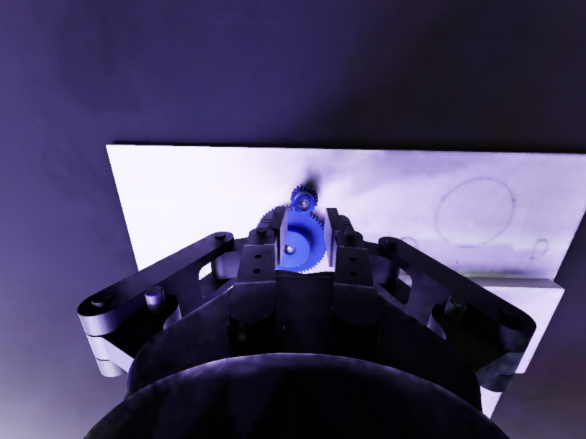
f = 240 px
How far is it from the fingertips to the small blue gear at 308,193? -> About 1.3 in from the small blue gear at 308,193.
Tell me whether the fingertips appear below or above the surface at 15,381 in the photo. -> The fingertips appear above the surface at 15,381 in the photo.
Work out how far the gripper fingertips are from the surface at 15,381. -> 16.8 in away.
